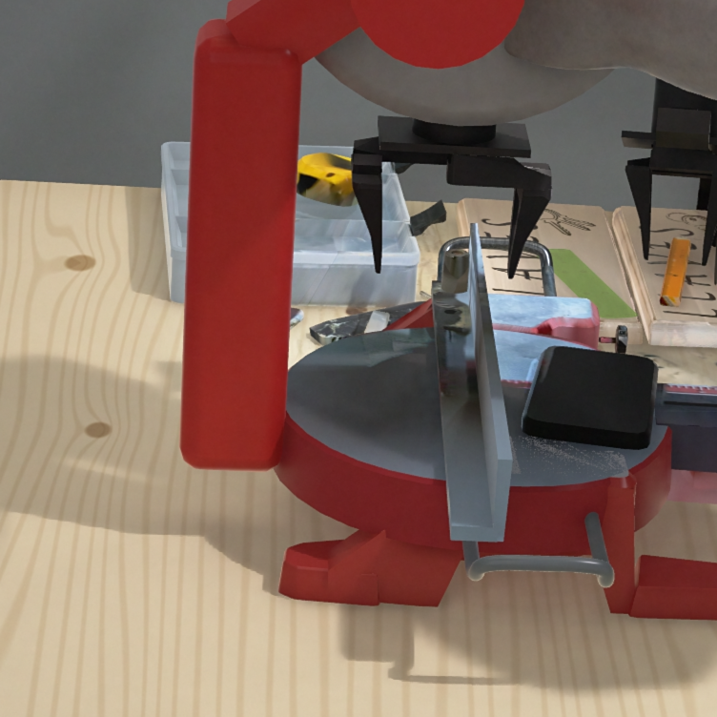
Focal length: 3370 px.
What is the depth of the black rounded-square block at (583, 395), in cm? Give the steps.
Real span ≈ 8.5 cm
Edge pixels: (530, 389), (654, 405)
Span in the image = √((654 − 530)² + (405 − 389)²) = 125 px
Depth = focal length × real span ÷ span in the image = 3370 × 8.5 ÷ 125 = 229.2 cm
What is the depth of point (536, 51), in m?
2.172
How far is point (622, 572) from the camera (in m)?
2.199
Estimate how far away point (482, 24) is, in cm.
197.1
